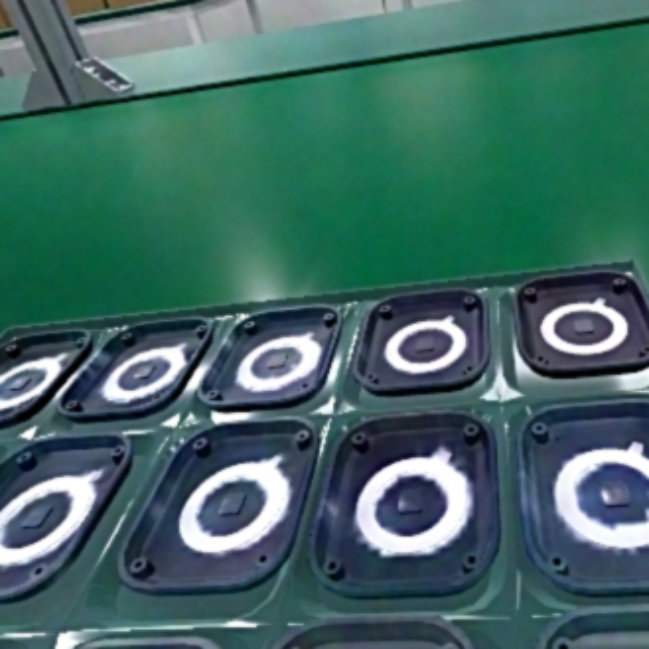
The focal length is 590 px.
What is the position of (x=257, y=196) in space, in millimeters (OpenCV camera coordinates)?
(-33, -74, 336)

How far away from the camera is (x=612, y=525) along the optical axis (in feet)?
0.36

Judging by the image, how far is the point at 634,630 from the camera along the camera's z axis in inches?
3.67

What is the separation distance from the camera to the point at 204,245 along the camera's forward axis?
0.30 m

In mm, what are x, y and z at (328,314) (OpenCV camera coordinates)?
(3, -5, 190)

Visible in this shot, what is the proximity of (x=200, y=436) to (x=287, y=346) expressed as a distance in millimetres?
41

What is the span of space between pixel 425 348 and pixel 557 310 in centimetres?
4.0

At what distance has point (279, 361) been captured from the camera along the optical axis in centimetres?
18.1

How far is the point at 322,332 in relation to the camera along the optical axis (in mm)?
189

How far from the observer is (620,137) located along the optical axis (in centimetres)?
28.3

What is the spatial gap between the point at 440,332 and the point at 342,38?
65.7 cm

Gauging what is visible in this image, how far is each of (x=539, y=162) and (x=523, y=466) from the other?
0.21m

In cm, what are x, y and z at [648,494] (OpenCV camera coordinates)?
(6.5, 3.3, 11.2)

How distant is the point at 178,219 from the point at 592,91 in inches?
10.64

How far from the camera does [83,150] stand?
51.9 cm

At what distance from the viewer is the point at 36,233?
368 millimetres

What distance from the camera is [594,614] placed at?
0.310 feet
